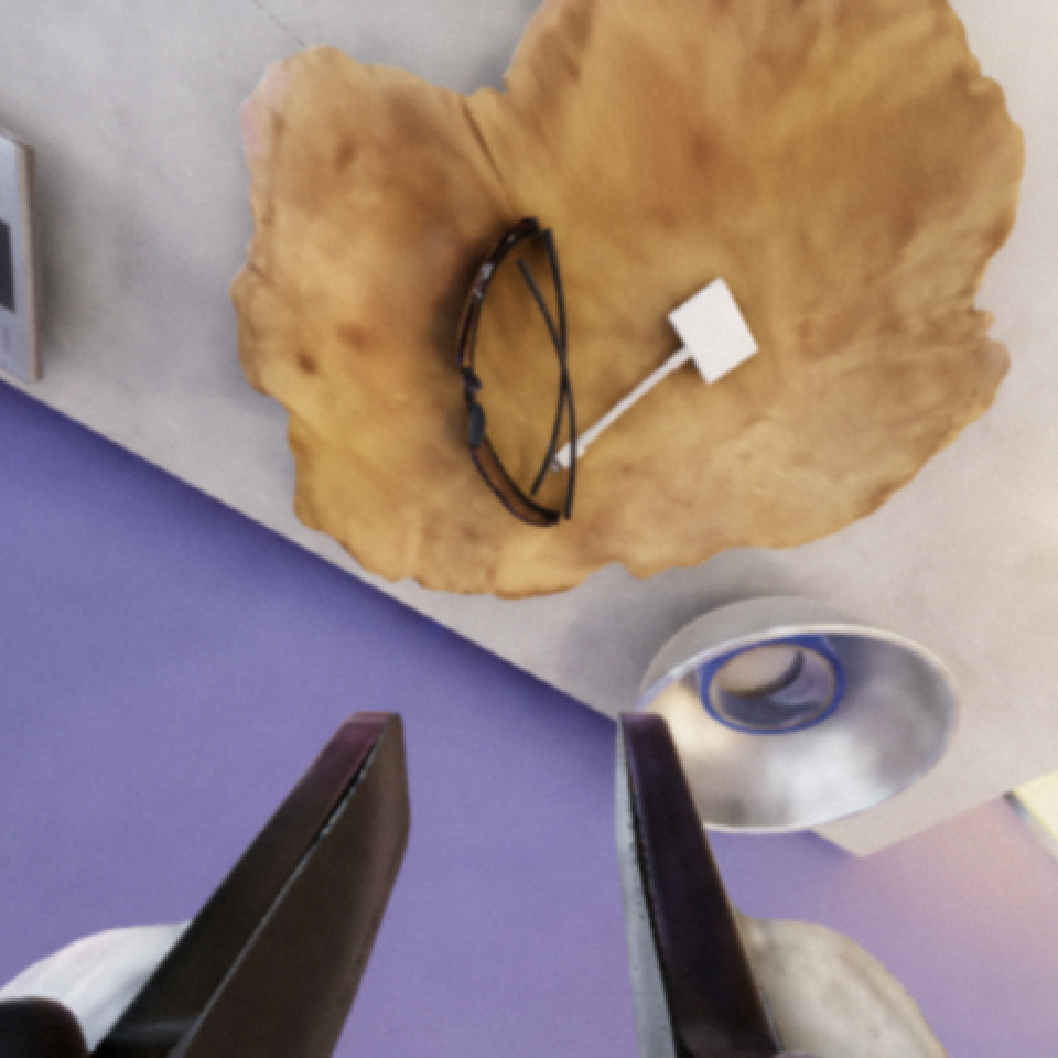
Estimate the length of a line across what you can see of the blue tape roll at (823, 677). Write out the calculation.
Real span ≈ 9.4 cm
Edge pixels: (701, 701), (843, 673)
Span in the image = sqrt((843 - 701)^2 + (701 - 673)^2) = 145 px
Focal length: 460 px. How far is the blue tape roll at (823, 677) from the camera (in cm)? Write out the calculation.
Depth = focal length * real span / span in the image = 460 * 9.4 / 145 = 29.8 cm
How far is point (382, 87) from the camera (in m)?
0.153
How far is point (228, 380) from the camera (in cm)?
24.5
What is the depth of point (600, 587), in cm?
31.3
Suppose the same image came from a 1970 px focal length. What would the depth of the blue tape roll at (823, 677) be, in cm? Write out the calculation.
Depth = focal length * real span / span in the image = 1970 * 9.4 / 145 = 127.7 cm
